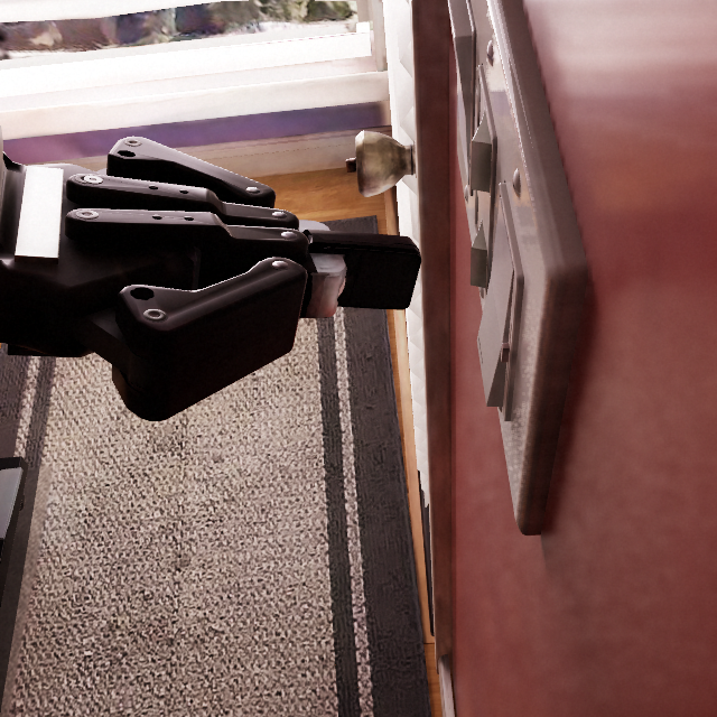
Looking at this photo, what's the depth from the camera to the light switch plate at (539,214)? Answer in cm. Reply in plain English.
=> I'd estimate 19.0 centimetres.
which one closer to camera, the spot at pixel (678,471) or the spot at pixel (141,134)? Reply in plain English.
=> The spot at pixel (678,471) is in front.
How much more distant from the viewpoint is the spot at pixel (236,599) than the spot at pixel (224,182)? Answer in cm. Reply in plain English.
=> by 113.0 centimetres
